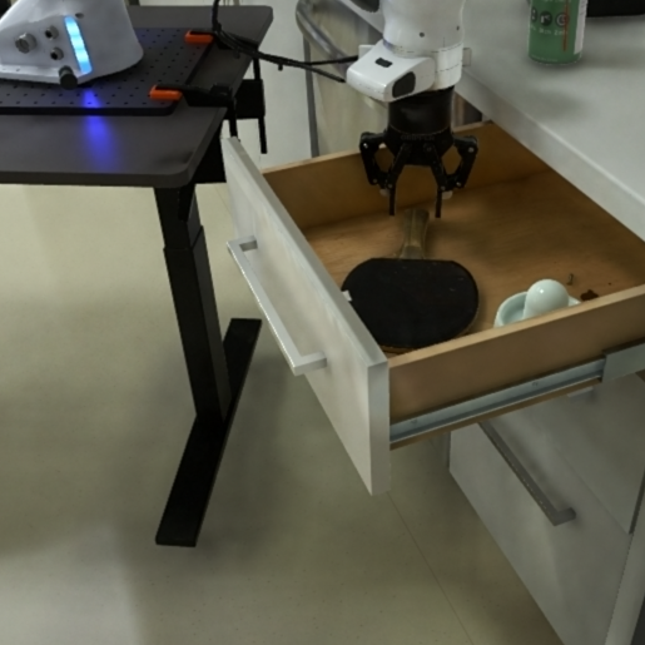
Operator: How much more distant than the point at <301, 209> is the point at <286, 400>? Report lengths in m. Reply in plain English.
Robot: Something like 0.80 m.
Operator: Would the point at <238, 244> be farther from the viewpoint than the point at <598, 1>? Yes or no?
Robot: No.
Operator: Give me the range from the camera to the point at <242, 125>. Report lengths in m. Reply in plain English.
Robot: 2.36 m from the camera.
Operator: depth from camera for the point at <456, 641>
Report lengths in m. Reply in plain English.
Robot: Roughly 1.40 m from the viewpoint.
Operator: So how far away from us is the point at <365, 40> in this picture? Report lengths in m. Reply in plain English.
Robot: It's roughly 1.36 m from the lens.
